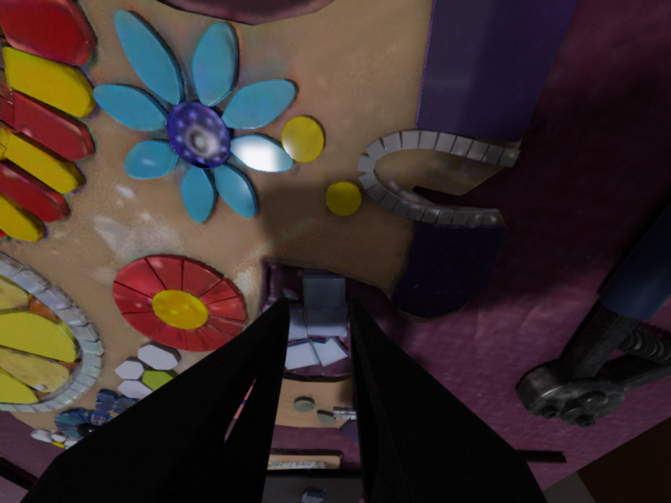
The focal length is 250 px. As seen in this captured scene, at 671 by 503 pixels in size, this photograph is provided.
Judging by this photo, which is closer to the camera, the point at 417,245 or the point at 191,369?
the point at 191,369

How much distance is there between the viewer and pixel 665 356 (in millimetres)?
124

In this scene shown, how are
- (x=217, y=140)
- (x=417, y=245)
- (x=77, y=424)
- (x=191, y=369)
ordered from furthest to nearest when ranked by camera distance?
(x=77, y=424), (x=417, y=245), (x=217, y=140), (x=191, y=369)

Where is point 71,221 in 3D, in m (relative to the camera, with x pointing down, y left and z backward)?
(-0.012, 0.104, -0.098)

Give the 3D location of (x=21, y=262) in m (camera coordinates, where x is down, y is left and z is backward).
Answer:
(0.005, 0.136, -0.109)

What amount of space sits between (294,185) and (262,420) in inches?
3.19

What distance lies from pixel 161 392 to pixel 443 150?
9.9cm

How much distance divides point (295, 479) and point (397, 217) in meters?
0.260

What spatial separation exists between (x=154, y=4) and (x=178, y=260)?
0.265ft

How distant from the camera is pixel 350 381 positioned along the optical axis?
0.152m

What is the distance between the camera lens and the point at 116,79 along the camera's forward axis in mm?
75

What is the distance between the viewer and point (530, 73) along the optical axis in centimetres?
7.1

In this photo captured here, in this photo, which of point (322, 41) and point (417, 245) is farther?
point (417, 245)

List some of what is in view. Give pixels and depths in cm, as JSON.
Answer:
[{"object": "blue handled tile nippers", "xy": [647, 276], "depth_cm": 10.0}]

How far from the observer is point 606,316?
118 millimetres

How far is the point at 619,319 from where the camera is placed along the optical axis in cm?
11.3

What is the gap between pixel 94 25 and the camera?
69mm

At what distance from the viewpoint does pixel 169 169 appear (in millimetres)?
86
